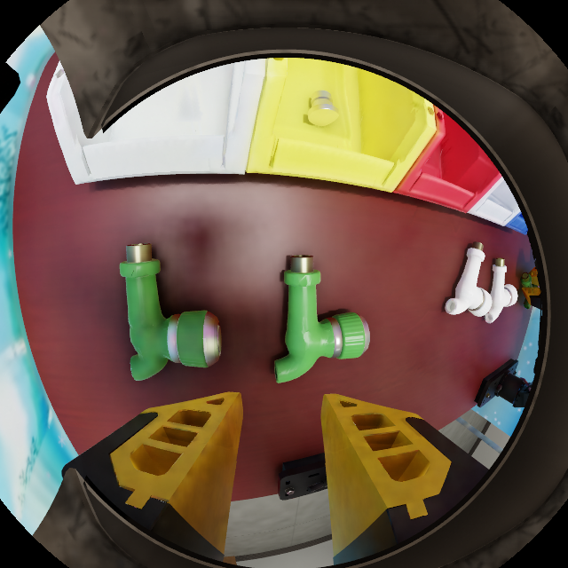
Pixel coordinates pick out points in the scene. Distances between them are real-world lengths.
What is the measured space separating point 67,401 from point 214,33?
30.2 centimetres

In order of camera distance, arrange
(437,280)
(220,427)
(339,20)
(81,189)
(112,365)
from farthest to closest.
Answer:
(437,280) > (112,365) > (81,189) > (220,427) > (339,20)

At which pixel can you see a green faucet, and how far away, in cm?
(159,342), 15.2 cm

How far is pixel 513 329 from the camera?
1.306ft

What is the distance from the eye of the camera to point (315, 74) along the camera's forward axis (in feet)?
0.545

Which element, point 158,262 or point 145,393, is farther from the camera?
point 145,393

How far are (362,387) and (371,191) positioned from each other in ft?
0.704

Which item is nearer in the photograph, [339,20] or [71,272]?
[339,20]

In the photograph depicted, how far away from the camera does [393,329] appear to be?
25.4 centimetres

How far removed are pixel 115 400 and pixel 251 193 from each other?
229 millimetres

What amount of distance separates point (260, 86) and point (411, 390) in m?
0.375

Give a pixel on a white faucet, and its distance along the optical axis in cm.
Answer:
(477, 302), 25.5 cm

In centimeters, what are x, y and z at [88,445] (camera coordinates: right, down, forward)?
(-22.9, 18.8, 17.7)

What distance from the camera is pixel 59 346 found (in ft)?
0.504

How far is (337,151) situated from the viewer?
0.458 feet

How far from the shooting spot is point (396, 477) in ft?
0.154

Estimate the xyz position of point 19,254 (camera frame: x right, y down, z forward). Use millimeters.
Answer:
(-235, -26, 126)

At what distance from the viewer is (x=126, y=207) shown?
15.4 centimetres

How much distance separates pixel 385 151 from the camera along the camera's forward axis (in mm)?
165
